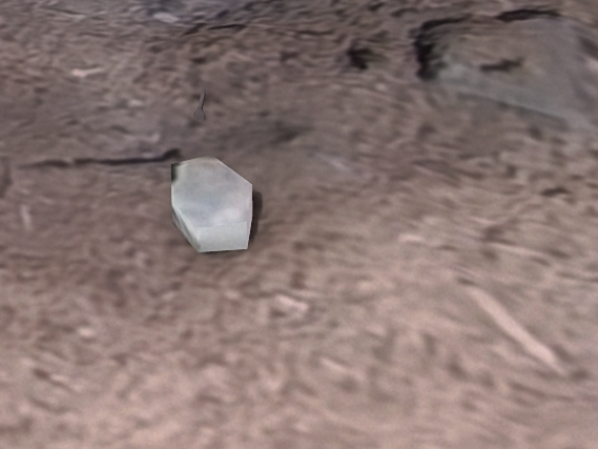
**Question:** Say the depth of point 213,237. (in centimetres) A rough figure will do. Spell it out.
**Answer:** seventy-two centimetres

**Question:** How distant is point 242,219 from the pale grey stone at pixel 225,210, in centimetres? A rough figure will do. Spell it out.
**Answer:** one centimetre

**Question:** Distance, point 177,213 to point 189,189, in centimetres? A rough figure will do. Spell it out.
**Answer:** one centimetre

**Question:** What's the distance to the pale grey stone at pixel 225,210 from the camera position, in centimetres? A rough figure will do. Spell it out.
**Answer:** seventy-three centimetres

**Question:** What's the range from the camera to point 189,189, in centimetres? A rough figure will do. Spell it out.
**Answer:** seventy-four centimetres

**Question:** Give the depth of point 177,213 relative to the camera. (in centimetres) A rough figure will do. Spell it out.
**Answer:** seventy-three centimetres

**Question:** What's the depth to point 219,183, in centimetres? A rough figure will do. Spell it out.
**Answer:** seventy-four centimetres

